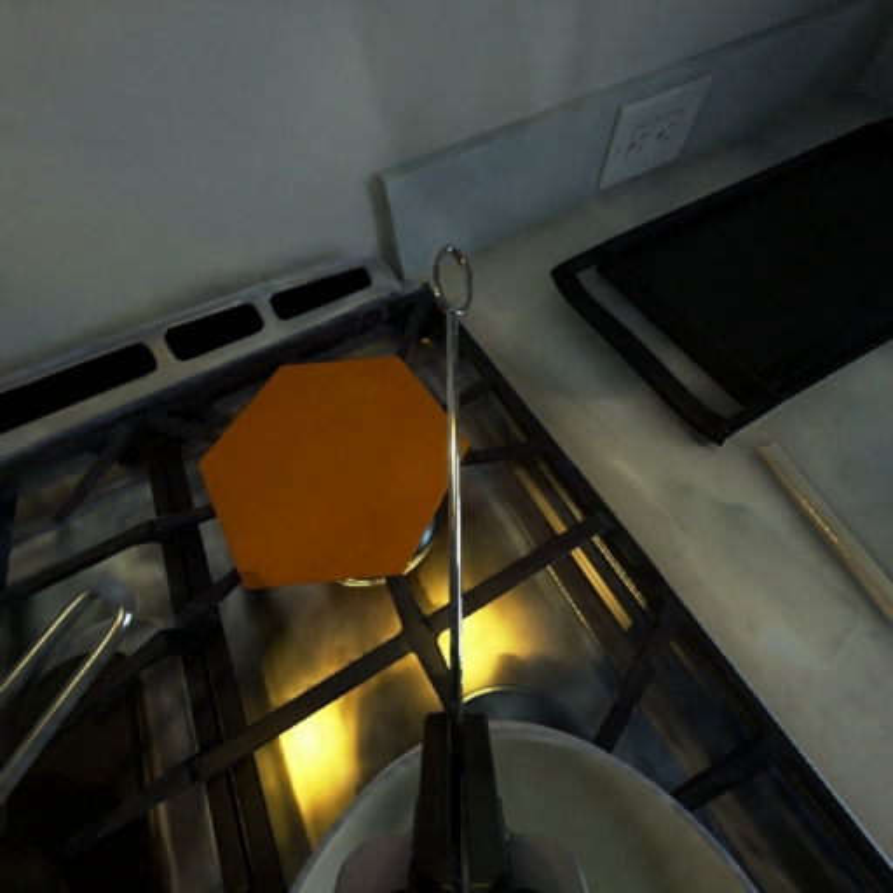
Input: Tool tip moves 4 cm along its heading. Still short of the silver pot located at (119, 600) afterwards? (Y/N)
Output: N.
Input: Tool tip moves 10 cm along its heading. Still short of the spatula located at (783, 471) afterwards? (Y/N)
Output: Y.
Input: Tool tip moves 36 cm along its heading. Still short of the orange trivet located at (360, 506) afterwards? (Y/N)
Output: N.
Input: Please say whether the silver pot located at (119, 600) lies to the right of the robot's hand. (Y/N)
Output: N.
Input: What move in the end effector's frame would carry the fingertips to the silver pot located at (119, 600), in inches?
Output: Left 4.3 in; up 1.1 in; forward 0.9 in.
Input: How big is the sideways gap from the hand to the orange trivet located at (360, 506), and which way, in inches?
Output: Left 2.4 in.
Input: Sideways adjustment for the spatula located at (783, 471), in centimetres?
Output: Right 25.6 cm.
